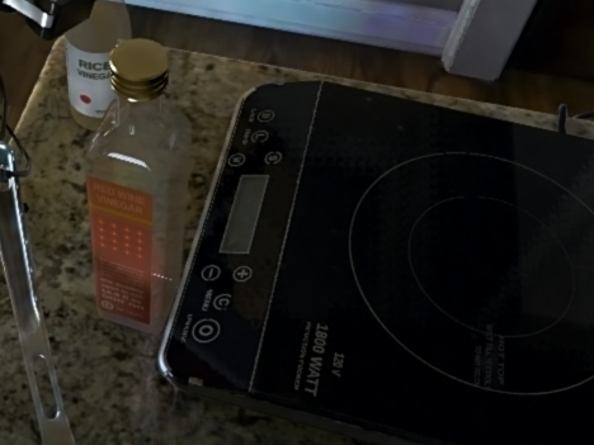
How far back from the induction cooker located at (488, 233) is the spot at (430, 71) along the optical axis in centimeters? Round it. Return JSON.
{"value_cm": 151}

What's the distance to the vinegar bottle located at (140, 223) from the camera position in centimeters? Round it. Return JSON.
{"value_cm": 48}

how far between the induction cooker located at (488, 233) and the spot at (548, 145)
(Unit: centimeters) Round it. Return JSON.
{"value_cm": 11}

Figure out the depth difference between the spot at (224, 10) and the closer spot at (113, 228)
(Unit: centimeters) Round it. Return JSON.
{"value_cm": 164}

